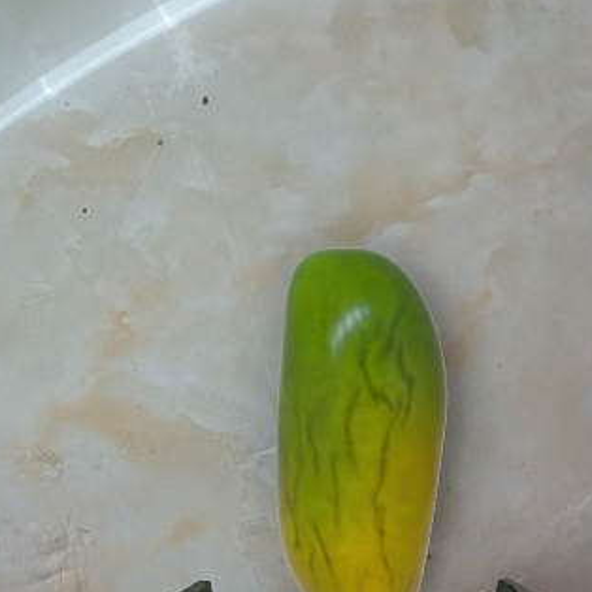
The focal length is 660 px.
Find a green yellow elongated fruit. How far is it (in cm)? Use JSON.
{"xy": [366, 353], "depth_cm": 17.3}
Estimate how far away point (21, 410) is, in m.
0.22
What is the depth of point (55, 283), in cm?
20.6
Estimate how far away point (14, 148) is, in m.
0.19
